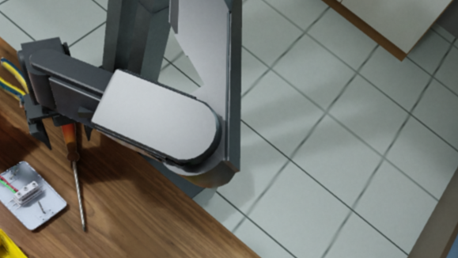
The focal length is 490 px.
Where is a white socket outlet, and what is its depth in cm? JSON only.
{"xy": [33, 212], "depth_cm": 86.9}
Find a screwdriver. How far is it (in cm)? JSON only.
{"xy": [71, 137], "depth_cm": 93.9}
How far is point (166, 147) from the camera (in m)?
0.582
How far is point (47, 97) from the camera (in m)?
0.706
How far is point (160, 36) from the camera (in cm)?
116.6
